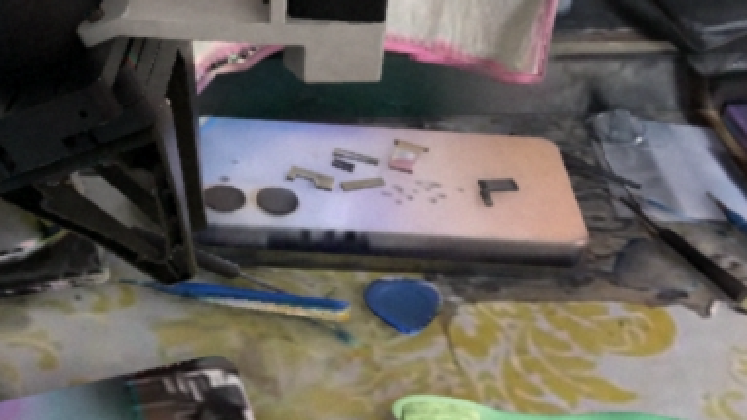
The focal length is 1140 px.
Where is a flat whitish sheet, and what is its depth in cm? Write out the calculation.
Position in the image: (675, 159)
Endpoints: (608, 167), (742, 176)
Span in the image = √((742 - 608)² + (176 - 167)²) = 134 px
True span ≈ 6.3 cm
Distance from the camera = focal length × true span / span in the image = 1140 × 6.3 / 134 = 53.6 cm
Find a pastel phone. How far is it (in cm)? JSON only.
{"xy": [414, 206], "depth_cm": 46.9}
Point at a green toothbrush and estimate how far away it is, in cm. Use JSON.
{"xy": [412, 417], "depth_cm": 38.6}
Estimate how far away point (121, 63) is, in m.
0.335
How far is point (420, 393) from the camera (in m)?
0.413
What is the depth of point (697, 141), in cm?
54.3
